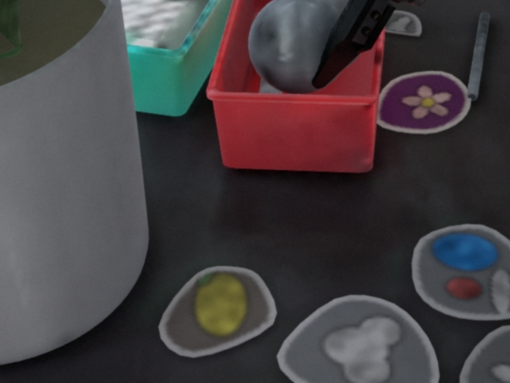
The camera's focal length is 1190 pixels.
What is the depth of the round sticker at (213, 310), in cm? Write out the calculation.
Physical size ~ 5.9 cm
Opposite edges: (160, 337), (265, 285)
Apparent size = sqrt((265 - 160)**2 + (337 - 285)**2) = 117 px
Distance = focal length * physical size / apparent size = 1190 * 5.9 / 117 = 60.0 cm
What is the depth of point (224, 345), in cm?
56.4
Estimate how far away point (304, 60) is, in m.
0.636
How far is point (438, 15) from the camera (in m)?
0.788
